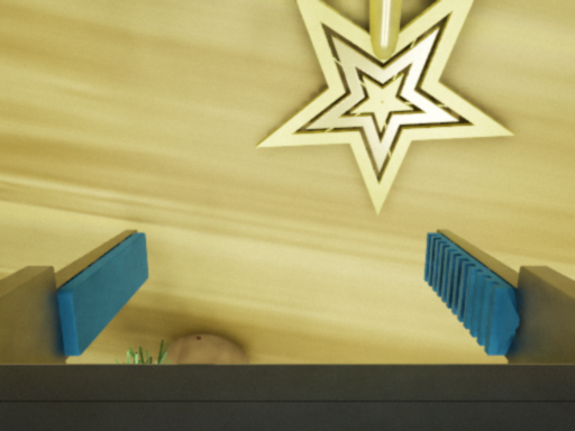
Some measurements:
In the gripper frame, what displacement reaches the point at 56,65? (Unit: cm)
left: 12.8 centimetres / up: 7.2 centimetres / forward: 11.6 centimetres
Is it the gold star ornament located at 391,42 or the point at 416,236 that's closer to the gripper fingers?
the gold star ornament located at 391,42
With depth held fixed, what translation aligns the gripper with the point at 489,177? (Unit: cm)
right: 12.4 centimetres / up: 0.8 centimetres
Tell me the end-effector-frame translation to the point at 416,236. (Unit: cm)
right: 8.7 centimetres / down: 3.4 centimetres / forward: 14.5 centimetres
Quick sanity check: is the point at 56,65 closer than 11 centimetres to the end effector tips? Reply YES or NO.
NO
